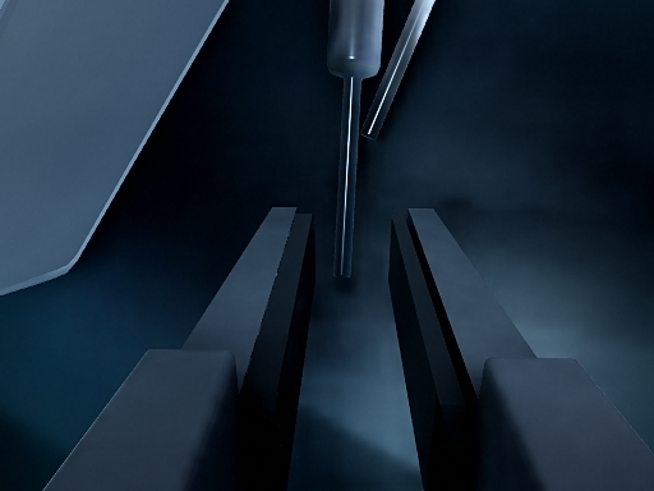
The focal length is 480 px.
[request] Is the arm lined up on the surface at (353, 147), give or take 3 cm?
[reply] Yep.
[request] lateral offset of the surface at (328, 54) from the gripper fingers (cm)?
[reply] left: 0.5
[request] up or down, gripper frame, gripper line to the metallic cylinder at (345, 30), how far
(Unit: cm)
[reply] up: 3.4
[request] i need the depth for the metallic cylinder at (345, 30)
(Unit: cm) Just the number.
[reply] 8.9
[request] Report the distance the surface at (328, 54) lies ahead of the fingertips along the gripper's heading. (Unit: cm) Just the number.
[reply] 2.4
